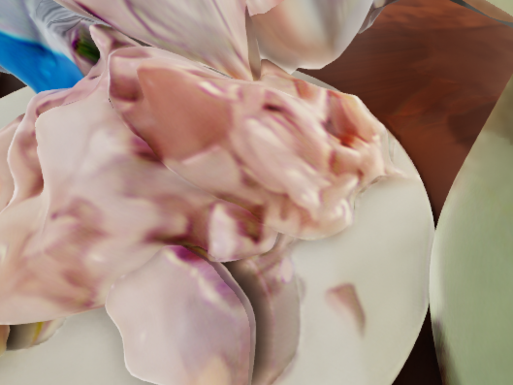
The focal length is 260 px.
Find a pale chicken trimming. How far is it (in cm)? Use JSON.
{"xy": [174, 322], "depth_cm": 7.2}
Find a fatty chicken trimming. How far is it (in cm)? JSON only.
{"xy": [285, 176], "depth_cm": 9.5}
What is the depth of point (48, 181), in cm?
7.1
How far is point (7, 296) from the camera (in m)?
0.068
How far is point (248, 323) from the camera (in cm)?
7.9
